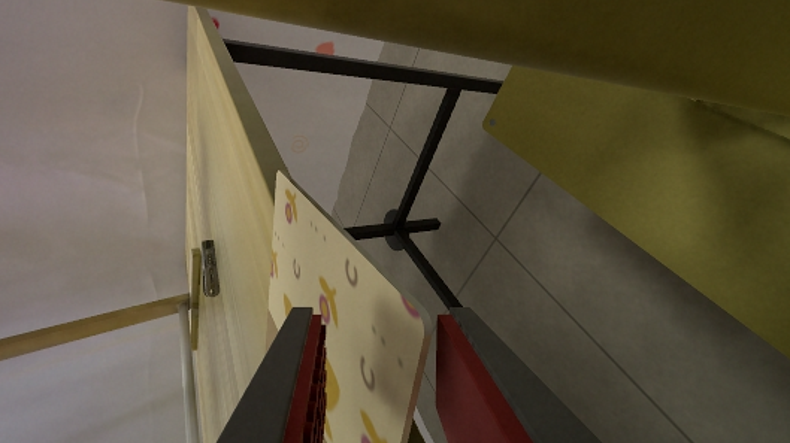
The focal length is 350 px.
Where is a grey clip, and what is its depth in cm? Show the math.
Location: (209, 251)
Edges: (208, 240), (211, 296)
Size in pixels = sqrt((211 - 208)**2 + (296 - 240)**2) = 56 px
Actual size ~ 5.7 cm
Depth = focal length * actual size / size in pixels = 350 * 5.7 / 56 = 35.6 cm
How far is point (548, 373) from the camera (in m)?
0.821
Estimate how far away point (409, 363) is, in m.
0.069
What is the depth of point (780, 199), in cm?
31.9
